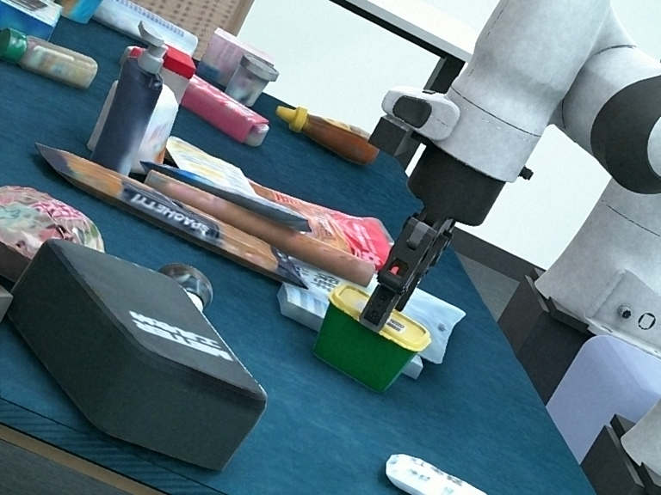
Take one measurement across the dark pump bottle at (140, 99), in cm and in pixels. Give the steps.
Actual span: about 4.1 cm
Edge pixels: (115, 91), (155, 105)
Span in the image = sqrt((155 - 115)^2 + (105 - 91)^2) = 42 px
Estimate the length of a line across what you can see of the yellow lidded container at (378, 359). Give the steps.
Actual span: about 8.0 cm
Edge pixels: (320, 327), (400, 374)
Span in the image = sqrt((400 - 320)^2 + (374 - 327)^2) = 93 px
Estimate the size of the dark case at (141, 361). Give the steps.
Actual span: about 20.5 cm
Edge pixels: (44, 240), (225, 466)
Span in the image = sqrt((225 - 44)^2 + (466 - 240)^2) = 290 px
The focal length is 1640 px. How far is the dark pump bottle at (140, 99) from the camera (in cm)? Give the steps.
Distance from the camera = focal length * actual span / span in the image = 1640 * 4.1 / 42 = 160.1 cm
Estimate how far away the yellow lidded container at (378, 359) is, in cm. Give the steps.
Distance from the camera = focal length * actual span / span in the image = 1640 * 8.0 / 93 = 141.1 cm
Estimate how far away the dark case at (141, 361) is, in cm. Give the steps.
Distance from the camera = focal length * actual span / span in the image = 1640 * 20.5 / 290 = 115.9 cm
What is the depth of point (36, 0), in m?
2.05
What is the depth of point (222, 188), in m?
1.63
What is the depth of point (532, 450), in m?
1.50
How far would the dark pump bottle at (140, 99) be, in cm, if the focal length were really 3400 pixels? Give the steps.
Distance from the camera = focal length * actual span / span in the image = 3400 * 4.1 / 42 = 331.9 cm
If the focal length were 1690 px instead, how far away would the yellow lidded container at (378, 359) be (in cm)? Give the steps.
Distance from the camera = focal length * actual span / span in the image = 1690 * 8.0 / 93 = 145.4 cm
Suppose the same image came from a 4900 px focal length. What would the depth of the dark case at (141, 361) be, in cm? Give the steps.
Distance from the camera = focal length * actual span / span in the image = 4900 * 20.5 / 290 = 346.4 cm
